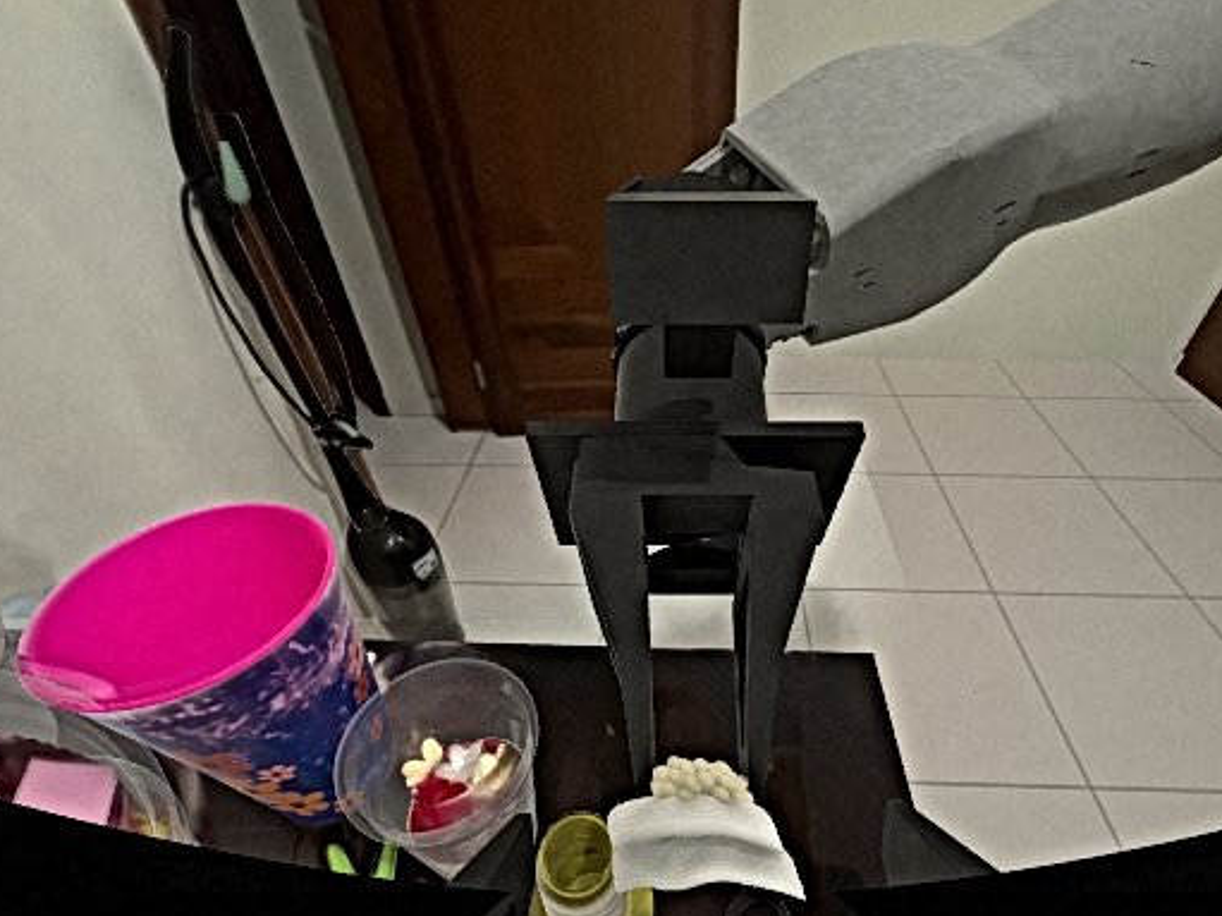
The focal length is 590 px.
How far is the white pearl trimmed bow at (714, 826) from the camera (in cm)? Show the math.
Actual span ≈ 3.4 cm
Endpoints: (607, 824), (774, 828)
Span in pixels = √((774 − 607)² + (828 − 824)²) = 167 px
Distance from the camera = focal length × actual span / span in pixels = 590 × 3.4 / 167 = 12.0 cm
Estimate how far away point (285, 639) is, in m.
0.210
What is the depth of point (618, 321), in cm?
13.0
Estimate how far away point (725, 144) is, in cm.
27.8
